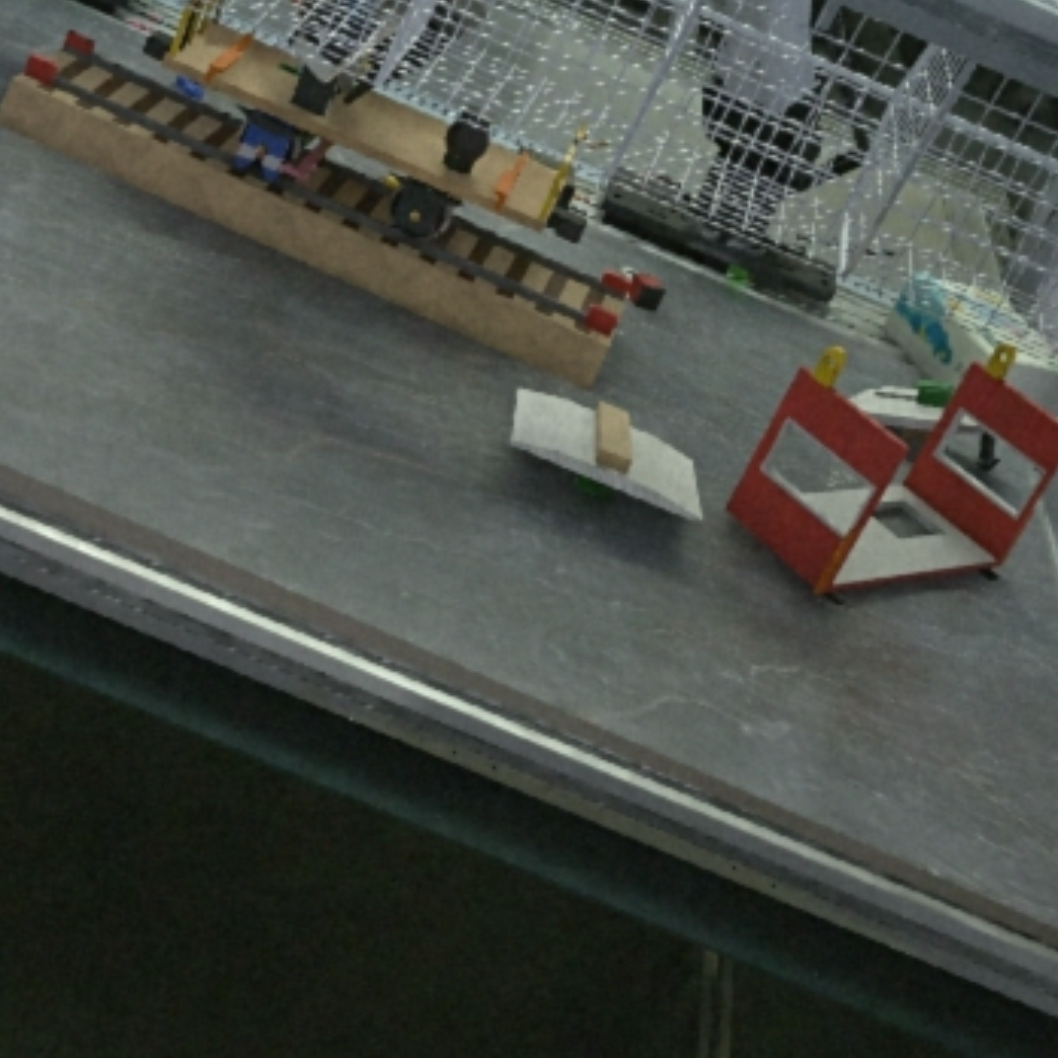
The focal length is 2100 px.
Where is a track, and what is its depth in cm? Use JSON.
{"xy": [472, 266], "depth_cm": 139.5}
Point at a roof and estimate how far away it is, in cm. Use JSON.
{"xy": [597, 442], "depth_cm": 124.3}
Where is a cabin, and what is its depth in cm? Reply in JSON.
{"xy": [956, 518], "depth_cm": 138.1}
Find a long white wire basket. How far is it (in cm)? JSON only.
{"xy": [843, 266], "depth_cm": 89.4}
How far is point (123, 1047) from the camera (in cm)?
181.4
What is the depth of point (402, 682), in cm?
103.0
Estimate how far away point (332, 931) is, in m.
2.039
